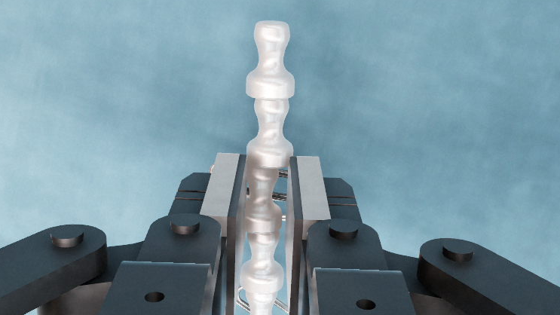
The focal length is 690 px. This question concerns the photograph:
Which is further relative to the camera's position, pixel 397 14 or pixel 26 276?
pixel 397 14

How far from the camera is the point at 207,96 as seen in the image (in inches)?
7.26

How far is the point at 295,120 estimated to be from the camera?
7.35 inches

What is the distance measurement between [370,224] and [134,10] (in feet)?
0.285

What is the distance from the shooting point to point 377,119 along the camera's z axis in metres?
0.187

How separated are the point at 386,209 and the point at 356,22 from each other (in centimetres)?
5.3

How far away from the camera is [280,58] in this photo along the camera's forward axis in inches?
5.83

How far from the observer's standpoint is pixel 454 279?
10.4 cm

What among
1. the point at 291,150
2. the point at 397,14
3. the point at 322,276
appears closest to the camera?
the point at 322,276

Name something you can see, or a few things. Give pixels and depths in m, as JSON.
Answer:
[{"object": "white knobbly rod", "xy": [273, 77], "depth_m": 0.147}]

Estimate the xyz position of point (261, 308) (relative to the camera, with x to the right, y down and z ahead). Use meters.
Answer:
(-0.004, 0.037, 0.168)

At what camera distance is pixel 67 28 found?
17.8 cm

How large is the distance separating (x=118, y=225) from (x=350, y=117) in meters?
0.072

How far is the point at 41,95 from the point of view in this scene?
18.4 centimetres

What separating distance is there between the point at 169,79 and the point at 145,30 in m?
0.014

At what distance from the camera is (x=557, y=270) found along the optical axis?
203 mm

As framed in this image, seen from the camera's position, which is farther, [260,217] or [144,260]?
[260,217]

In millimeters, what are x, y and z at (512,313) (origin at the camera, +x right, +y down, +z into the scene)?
(32, 22, 96)
